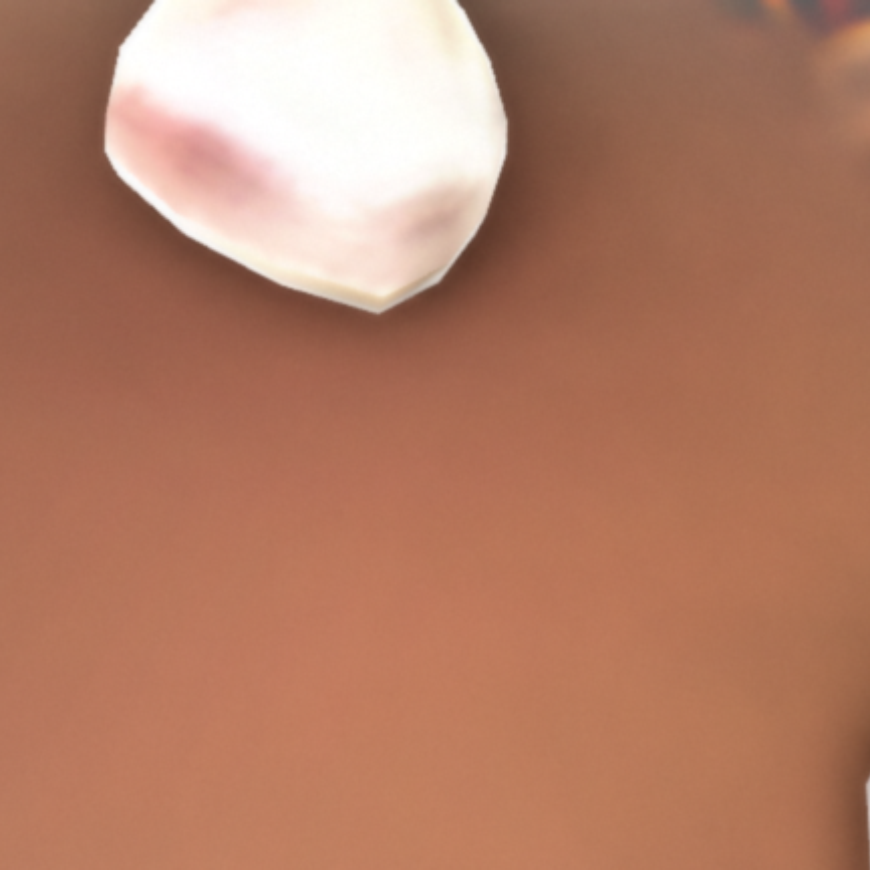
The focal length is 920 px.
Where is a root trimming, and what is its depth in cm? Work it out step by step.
Pixel: (248, 95)
Opposite edges: (108, 157), (505, 157)
Size in the image = 505 − 108 = 397 px
Real size ≈ 4.1 cm
Distance from the camera = focal length × real size ÷ size in the image = 920 × 4.1 ÷ 397 = 9.5 cm
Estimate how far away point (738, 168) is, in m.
0.117
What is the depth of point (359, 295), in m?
0.090
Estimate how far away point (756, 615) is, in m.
0.084
